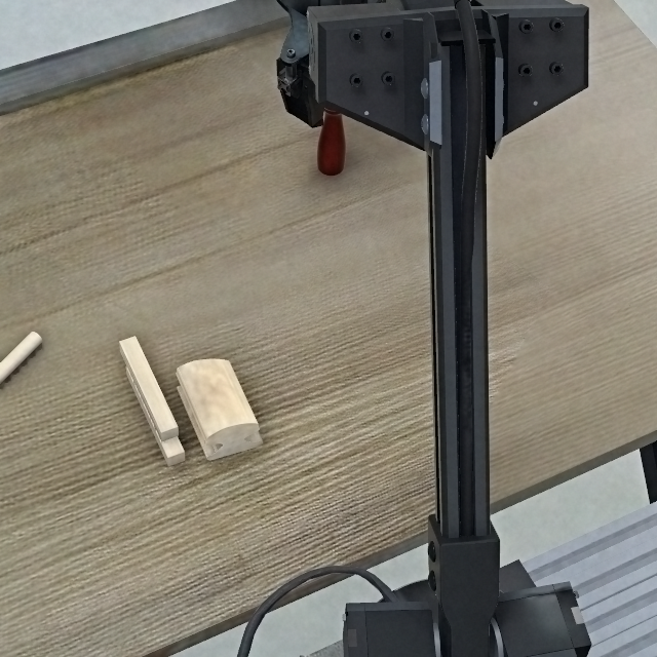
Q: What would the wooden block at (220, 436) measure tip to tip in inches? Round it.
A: 2
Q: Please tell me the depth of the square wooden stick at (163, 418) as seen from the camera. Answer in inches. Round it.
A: 33
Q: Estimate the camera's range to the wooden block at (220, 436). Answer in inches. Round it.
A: 33
